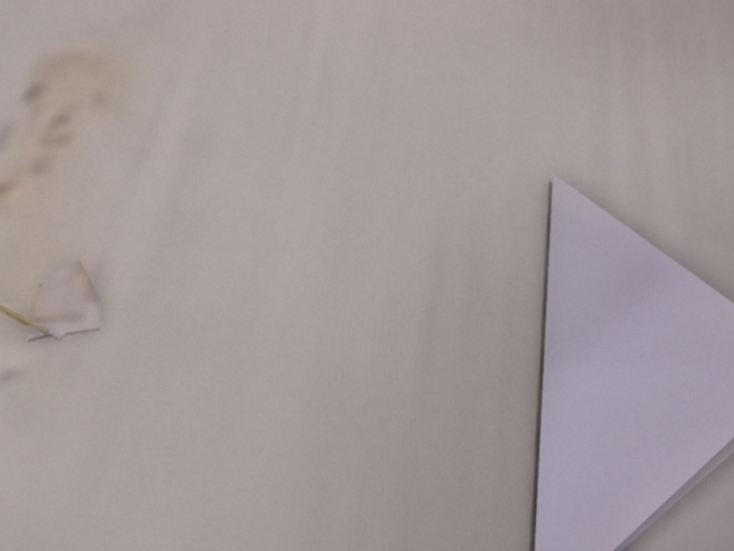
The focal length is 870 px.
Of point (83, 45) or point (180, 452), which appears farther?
point (83, 45)

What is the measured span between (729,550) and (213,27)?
0.261 meters

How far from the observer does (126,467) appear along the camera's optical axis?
10.05 inches

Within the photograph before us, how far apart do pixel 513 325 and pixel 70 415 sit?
0.449ft

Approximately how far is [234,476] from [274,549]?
2.5 centimetres

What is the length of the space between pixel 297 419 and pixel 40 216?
12.5 cm

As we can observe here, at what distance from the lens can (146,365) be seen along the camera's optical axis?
27.2cm

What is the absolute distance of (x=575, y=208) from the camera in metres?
0.275

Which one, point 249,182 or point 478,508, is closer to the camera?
point 478,508

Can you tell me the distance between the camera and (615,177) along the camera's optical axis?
286 mm

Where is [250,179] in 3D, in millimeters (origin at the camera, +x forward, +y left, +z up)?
(305, 40, 33)

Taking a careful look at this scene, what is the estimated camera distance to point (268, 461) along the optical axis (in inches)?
9.86

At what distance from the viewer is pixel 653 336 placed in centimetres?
24.3

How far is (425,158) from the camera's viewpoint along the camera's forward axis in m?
0.300

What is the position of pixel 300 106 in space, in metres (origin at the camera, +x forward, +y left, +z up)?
(0.320, 0.024, 0.062)

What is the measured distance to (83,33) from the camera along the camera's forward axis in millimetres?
355

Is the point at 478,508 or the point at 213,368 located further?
the point at 213,368
